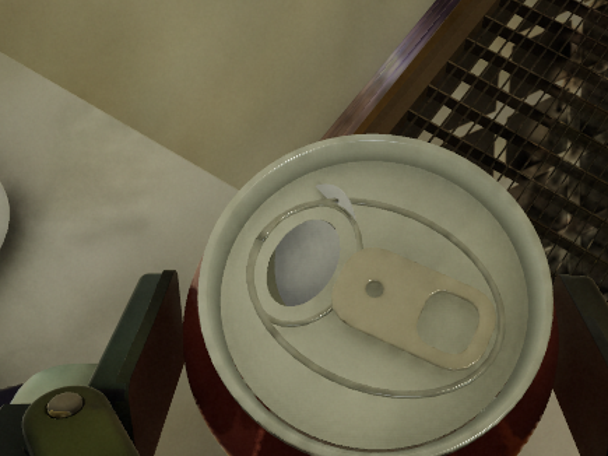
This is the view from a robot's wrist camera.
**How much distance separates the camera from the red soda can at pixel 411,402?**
10.8 centimetres

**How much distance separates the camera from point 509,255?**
11.8 centimetres

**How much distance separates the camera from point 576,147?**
106.7 centimetres

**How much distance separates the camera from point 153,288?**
13.9 centimetres

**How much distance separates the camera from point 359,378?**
11.0 centimetres

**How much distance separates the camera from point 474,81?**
109.2 centimetres

